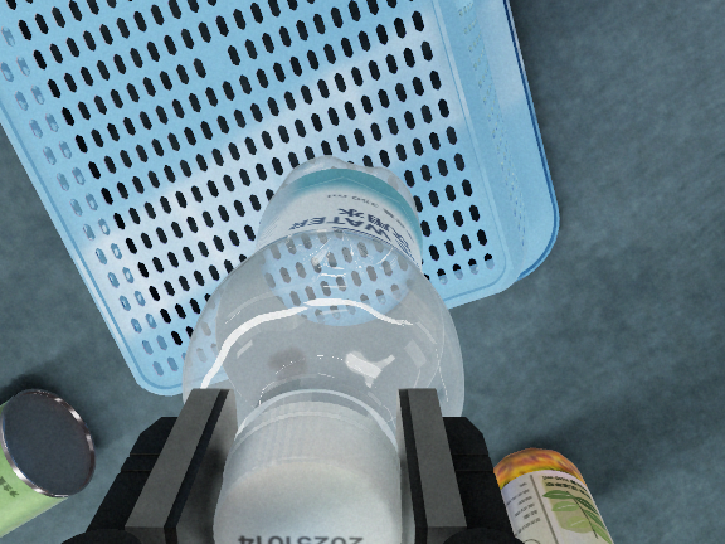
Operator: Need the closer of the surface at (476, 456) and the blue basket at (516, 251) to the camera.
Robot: the surface at (476, 456)
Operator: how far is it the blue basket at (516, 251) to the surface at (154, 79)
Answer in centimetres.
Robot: 17.1cm
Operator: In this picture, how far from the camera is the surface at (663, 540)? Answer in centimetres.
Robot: 47.8cm
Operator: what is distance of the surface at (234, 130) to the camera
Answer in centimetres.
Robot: 27.7cm
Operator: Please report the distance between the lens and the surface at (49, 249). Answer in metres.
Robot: 0.400m
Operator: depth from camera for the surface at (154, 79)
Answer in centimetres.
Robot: 27.0cm
